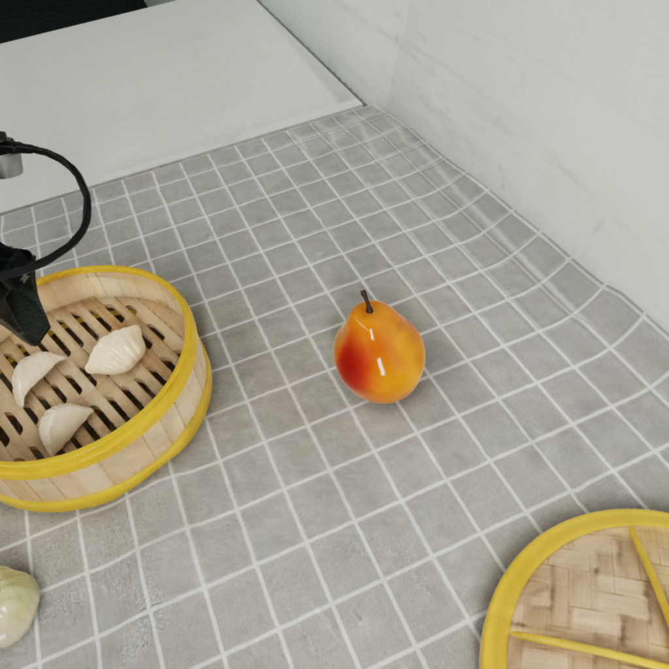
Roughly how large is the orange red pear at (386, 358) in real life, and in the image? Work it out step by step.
Actual size ~ 7.8 cm
Endpoints: (339, 328), (419, 380)
Size in the image = sqrt((419 - 339)**2 + (380 - 328)**2) = 95 px
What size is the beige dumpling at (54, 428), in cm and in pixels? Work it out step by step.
Actual size ~ 3.7 cm
Endpoints: (42, 442), (75, 405)
Size in the image = sqrt((75 - 42)**2 + (442 - 405)**2) = 50 px
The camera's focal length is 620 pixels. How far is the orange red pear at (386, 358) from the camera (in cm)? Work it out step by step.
Distance from the camera = focal length * actual size / size in the image = 620 * 7.8 / 95 = 50.9 cm
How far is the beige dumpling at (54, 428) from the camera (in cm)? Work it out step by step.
Distance from the camera = focal length * actual size / size in the image = 620 * 3.7 / 50 = 45.9 cm
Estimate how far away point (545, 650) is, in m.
0.37
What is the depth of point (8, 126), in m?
0.96
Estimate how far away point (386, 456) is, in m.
0.50
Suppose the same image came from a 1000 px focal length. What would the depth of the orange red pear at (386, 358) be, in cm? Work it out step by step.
Distance from the camera = focal length * actual size / size in the image = 1000 * 7.8 / 95 = 82.1 cm
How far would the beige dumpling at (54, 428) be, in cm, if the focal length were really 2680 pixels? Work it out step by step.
Distance from the camera = focal length * actual size / size in the image = 2680 * 3.7 / 50 = 198.3 cm
